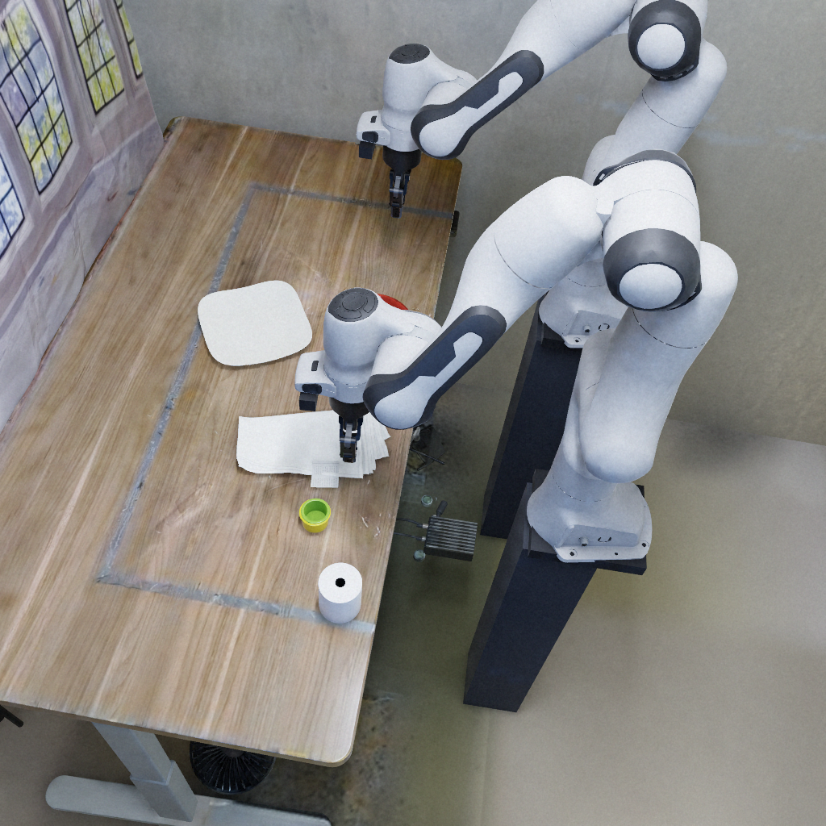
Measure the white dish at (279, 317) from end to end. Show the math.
True size: about 21.2 cm
Opposite edges: (203, 335), (304, 313)
Size in the image = sqrt((304 - 203)^2 + (335 - 313)^2) = 103 px
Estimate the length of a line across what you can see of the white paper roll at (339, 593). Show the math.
True size: about 6.7 cm
Opposite edges: (318, 593), (361, 593)
Size in the image = 361 - 318 = 43 px
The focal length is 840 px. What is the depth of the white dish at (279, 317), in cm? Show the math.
Depth = focal length * true size / size in the image = 840 * 21.2 / 103 = 172.9 cm
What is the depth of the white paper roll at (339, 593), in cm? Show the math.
Depth = focal length * true size / size in the image = 840 * 6.7 / 43 = 130.9 cm
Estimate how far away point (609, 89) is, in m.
1.936
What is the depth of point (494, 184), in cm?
218.7
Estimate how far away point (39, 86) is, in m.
1.456
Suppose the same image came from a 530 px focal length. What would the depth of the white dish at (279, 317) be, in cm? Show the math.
Depth = focal length * true size / size in the image = 530 * 21.2 / 103 = 109.1 cm
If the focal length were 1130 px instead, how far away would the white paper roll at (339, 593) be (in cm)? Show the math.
Depth = focal length * true size / size in the image = 1130 * 6.7 / 43 = 176.1 cm
